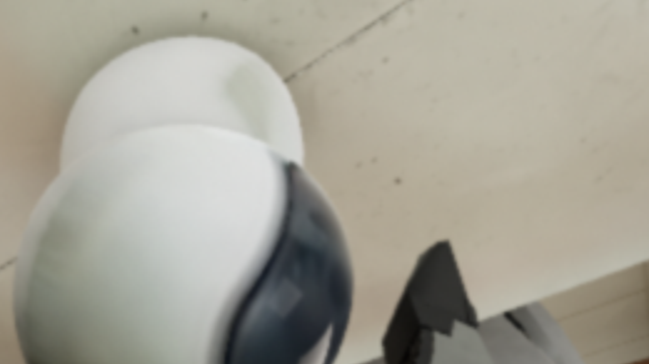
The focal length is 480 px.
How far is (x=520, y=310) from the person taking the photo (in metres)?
0.575

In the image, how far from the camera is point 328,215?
102 millimetres

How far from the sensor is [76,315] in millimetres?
72

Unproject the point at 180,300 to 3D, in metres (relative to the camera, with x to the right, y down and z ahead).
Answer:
(-0.025, 0.020, 0.074)

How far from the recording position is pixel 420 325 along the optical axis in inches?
4.18

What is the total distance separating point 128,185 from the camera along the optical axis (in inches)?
3.17

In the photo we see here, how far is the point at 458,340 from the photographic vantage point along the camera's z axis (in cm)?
10.5

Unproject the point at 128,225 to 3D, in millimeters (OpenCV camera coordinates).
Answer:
(-35, 8, 76)

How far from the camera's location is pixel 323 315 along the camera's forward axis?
3.59 inches

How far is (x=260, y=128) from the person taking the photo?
0.128 m

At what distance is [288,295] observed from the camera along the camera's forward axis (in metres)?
0.084

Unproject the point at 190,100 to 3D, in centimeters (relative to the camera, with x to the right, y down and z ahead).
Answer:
(-3.6, -2.0, 11.9)
